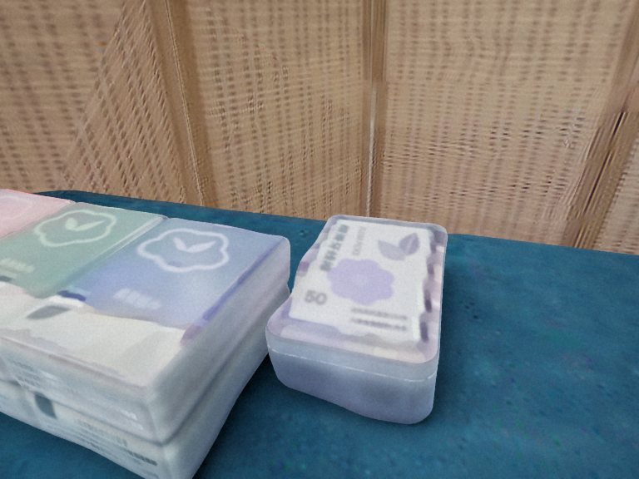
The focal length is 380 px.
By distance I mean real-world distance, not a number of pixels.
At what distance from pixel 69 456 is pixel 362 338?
101mm

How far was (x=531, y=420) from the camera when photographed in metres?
0.129

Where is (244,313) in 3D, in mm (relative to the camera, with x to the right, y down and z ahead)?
(-25, 24, 127)

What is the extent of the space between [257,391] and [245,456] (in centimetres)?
2.4

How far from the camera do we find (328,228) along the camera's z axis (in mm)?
183

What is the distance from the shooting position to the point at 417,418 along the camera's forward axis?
12.6 centimetres

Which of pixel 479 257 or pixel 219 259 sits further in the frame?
pixel 479 257

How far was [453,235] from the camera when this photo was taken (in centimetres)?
23.5

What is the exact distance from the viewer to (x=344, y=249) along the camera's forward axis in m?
0.167

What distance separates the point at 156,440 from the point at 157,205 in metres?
0.215

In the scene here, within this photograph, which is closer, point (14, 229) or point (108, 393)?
point (108, 393)

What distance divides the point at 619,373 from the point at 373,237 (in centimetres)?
10.7

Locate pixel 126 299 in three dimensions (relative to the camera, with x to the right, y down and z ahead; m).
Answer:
(-0.059, 0.019, 0.118)

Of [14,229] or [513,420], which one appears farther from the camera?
[14,229]

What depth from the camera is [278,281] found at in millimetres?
148

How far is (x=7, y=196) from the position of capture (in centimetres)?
19.0

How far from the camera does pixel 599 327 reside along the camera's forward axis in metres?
0.165
